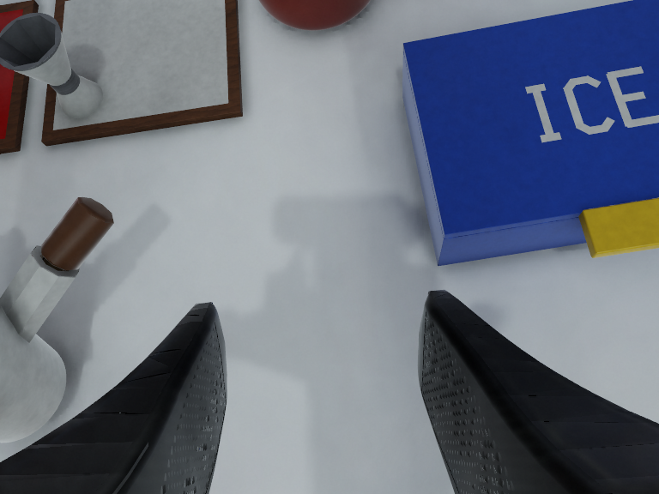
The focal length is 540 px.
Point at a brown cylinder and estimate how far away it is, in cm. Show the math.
Position in the image: (84, 225)
Endpoints: (58, 222), (93, 249)
Size in pixels = √((93 − 58)² + (249 − 222)²) = 44 px
Physical size ≈ 1.9 cm
Distance = focal length × physical size ÷ size in pixels = 540 × 1.9 ÷ 44 = 23.3 cm
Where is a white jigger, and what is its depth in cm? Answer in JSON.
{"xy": [21, 51], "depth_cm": 33.8}
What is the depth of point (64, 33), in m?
0.40
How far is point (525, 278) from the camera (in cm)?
30.8
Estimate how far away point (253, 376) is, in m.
0.31
